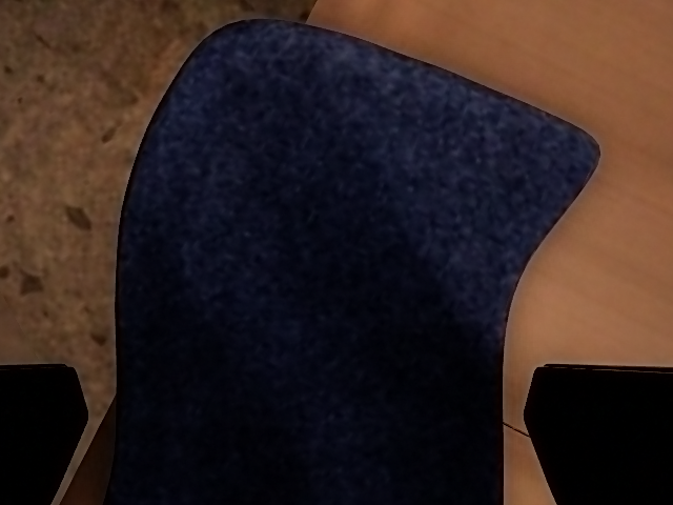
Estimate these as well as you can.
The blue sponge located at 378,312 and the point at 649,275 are 6.3 centimetres apart.
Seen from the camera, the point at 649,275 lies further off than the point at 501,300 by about 2.3 centimetres.
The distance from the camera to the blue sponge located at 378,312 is 10.0 centimetres.
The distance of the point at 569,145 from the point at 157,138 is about 7.1 centimetres.
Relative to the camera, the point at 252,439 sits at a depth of 9.8 centimetres.
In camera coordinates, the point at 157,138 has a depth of 10.1 centimetres.
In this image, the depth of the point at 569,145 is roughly 10.2 centimetres.
